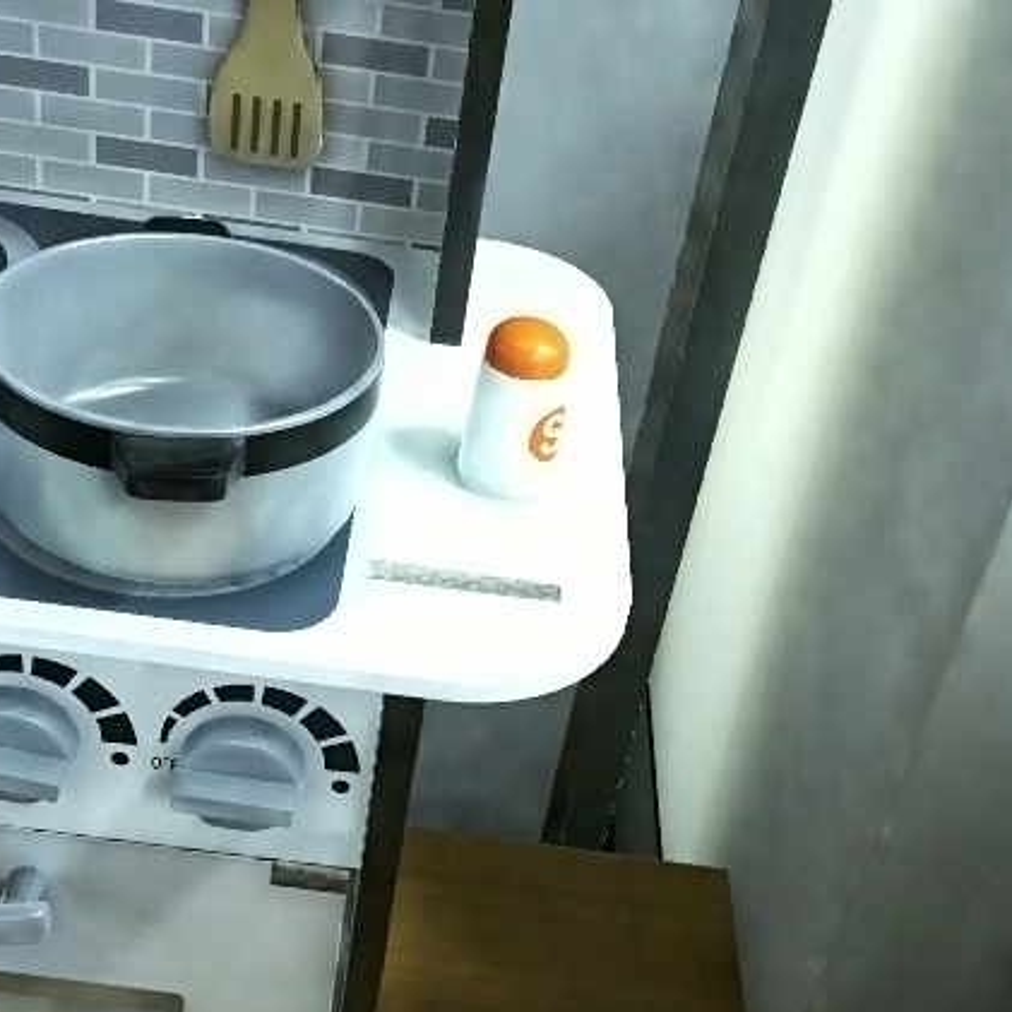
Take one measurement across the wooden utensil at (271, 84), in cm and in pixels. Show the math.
True size ≈ 4.3 cm
Edges: (214, 84), (321, 84)
Apparent size = 321 - 214 = 107 px
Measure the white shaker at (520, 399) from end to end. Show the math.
True size ≈ 6.1 cm
Edges: (501, 497), (537, 317)
Apparent size = √((537 - 501)² + (497 - 317)²) = 184 px
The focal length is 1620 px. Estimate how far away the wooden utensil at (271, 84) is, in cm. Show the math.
Distance = focal length × true size / apparent size = 1620 × 4.3 / 107 = 65.1 cm
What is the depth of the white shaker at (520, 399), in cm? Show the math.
Distance = focal length × true size / apparent size = 1620 × 6.1 / 184 = 53.7 cm
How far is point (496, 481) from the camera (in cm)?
54.5
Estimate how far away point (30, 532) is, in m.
0.49
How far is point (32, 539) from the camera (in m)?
0.49
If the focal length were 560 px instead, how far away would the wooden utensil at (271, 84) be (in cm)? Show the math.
Distance = focal length × true size / apparent size = 560 × 4.3 / 107 = 22.5 cm
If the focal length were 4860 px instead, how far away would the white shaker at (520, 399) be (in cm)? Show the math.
Distance = focal length × true size / apparent size = 4860 × 6.1 / 184 = 161.1 cm
